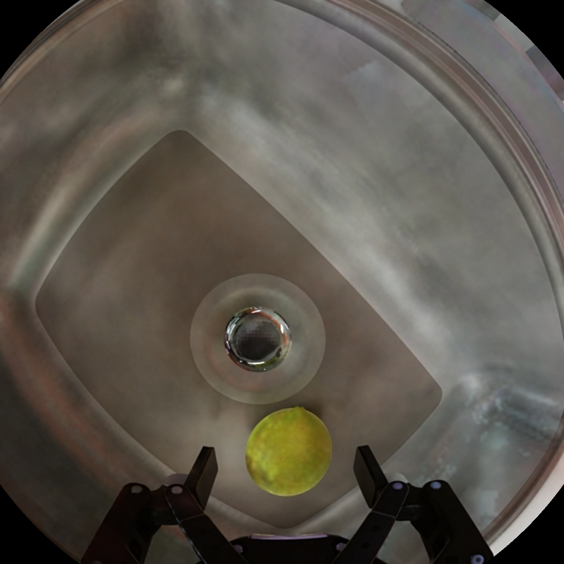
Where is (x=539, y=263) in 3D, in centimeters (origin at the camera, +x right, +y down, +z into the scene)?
(11.3, -0.8, 6.1)

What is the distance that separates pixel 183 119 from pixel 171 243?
4.03 inches

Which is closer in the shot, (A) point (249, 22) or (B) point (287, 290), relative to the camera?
(A) point (249, 22)

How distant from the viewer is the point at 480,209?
0.076m

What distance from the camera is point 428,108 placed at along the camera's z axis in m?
0.061

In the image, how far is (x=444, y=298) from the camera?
139 millimetres

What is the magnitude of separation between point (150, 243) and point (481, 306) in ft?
0.729

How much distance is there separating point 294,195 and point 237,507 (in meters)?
0.258

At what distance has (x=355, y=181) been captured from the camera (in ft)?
0.426

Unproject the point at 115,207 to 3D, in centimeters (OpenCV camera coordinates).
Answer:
(-12.3, -5.5, 14.1)

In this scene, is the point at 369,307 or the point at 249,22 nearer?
the point at 249,22

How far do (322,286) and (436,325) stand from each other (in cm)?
9.4

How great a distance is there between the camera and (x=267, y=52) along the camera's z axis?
8.5 cm

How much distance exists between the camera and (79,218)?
0.137 meters

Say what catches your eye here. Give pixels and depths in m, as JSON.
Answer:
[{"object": "yellow green lime", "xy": [304, 444], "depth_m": 0.104}]

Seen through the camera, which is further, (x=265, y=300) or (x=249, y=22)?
(x=265, y=300)

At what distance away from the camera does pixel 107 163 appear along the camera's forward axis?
136mm

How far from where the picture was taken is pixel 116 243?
14.1 centimetres
